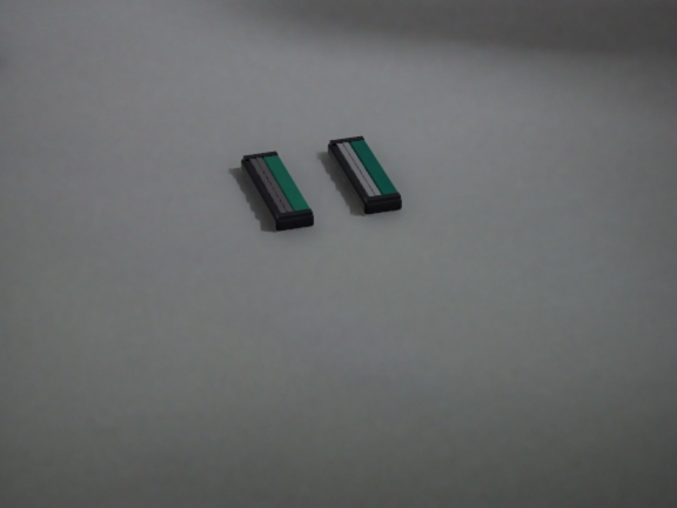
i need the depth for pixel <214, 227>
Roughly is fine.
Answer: approx. 73 cm
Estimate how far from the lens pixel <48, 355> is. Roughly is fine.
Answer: approx. 67 cm
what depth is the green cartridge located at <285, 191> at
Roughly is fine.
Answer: approx. 73 cm
